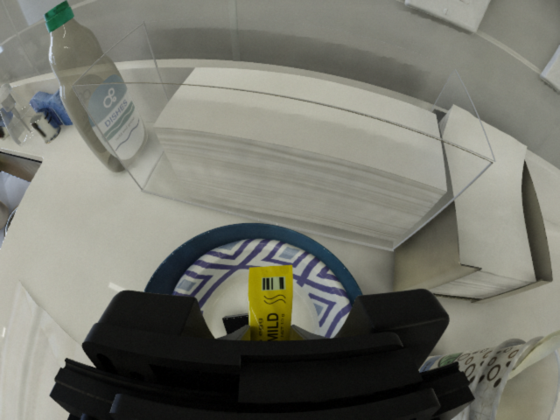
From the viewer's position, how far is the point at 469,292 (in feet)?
0.69

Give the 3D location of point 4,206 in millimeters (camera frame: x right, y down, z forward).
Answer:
(-784, -9, 415)

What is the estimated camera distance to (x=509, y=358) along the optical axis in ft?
0.30

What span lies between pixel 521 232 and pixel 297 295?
0.788 feet

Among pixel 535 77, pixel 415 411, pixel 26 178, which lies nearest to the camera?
pixel 415 411

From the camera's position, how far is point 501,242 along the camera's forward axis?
0.564ft

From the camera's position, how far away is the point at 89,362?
18.3cm

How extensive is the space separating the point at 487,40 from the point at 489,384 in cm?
27.3

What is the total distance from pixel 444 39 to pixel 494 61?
60mm

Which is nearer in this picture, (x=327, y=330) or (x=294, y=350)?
(x=294, y=350)

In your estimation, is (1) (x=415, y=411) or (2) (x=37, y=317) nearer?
(1) (x=415, y=411)

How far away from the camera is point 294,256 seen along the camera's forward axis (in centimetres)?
19.7

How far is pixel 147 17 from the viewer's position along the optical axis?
0.20m

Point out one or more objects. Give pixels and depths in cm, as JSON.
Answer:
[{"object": "clear container", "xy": [168, 156], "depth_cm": 20.1}, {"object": "blue bowl", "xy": [216, 239], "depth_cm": 19.8}]

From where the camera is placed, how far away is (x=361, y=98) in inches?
7.70

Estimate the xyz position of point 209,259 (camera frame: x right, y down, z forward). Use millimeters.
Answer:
(-57, 40, 196)

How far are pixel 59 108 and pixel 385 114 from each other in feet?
1.61

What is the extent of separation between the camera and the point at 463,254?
0.17 meters
